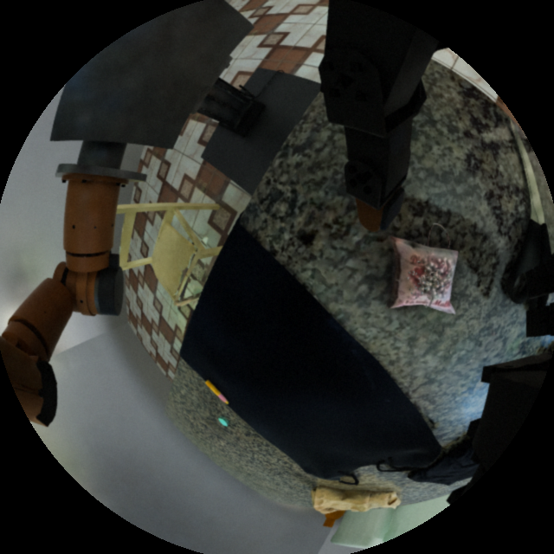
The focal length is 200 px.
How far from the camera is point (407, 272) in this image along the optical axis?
142 millimetres

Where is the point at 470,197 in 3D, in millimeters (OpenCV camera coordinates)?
(179, -73, 109)

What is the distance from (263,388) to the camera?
0.938 feet

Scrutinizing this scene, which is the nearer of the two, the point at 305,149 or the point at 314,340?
the point at 305,149

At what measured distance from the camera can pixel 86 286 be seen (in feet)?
0.921

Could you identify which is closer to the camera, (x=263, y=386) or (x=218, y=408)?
(x=263, y=386)

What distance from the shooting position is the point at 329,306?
207mm

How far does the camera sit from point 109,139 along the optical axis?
193 mm

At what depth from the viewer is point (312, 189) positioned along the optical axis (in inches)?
7.23

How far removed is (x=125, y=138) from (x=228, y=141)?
23.42 inches

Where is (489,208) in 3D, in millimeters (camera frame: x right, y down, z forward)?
(201, -65, 99)

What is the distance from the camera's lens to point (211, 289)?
0.913 ft

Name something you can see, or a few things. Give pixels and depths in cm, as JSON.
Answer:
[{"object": "wooden chair", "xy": [169, 268], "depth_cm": 106.2}, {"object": "pink pincushion", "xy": [434, 286], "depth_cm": 13.0}, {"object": "folded beige garment", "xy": [323, 495], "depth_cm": 28.8}]

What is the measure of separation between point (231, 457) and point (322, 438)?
57.0 cm

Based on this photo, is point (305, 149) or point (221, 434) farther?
point (221, 434)

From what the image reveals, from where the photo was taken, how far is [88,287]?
0.943 feet

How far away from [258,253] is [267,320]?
8.3 cm

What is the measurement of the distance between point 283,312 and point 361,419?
0.658 ft
